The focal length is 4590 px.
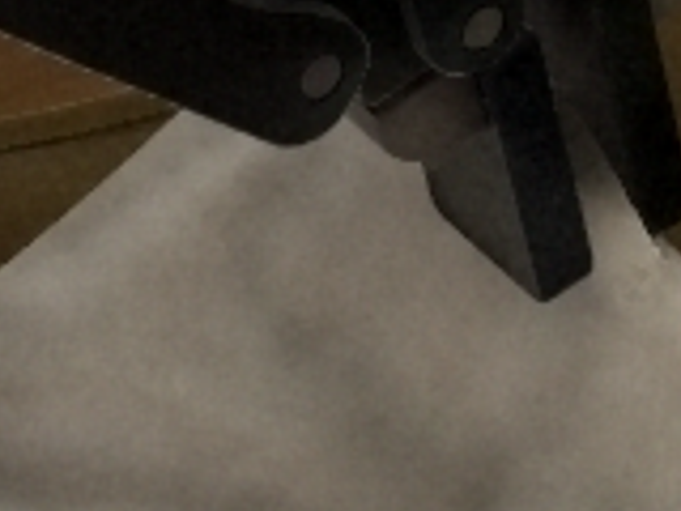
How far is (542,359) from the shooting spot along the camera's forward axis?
1.642 feet

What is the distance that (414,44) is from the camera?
456mm

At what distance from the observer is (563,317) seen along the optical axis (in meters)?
0.496

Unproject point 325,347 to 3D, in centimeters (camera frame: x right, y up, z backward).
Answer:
(-0.2, -1.0, -52.8)

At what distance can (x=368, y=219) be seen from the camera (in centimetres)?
52.0

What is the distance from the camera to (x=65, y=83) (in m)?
1.377

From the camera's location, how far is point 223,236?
539 mm

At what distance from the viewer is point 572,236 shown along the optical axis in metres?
0.484

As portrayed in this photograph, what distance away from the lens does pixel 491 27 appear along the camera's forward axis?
0.455m

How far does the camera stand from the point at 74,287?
0.544 m
